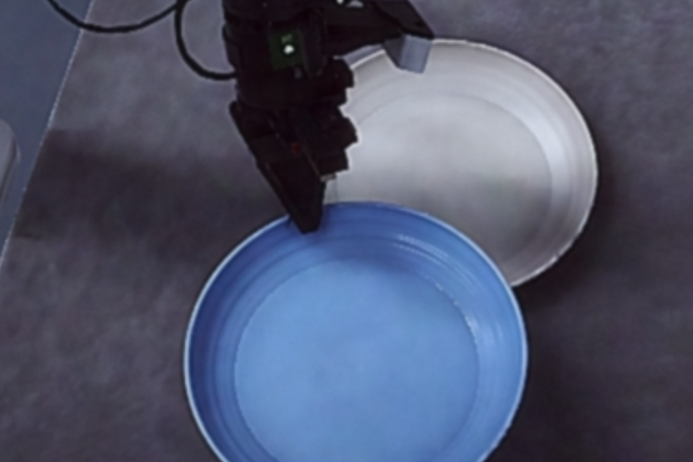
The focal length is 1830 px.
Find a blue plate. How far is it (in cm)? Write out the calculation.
Pixel: (354, 387)
Edges: (183, 359), (527, 359)
Apparent size = 527 − 183 = 344 px
Physical size ≈ 20.0 cm
Depth = focal length × physical size / apparent size = 1830 × 20.0 / 344 = 106.4 cm
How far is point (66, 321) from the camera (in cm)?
116.5
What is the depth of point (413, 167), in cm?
122.9
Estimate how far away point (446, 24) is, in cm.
129.9
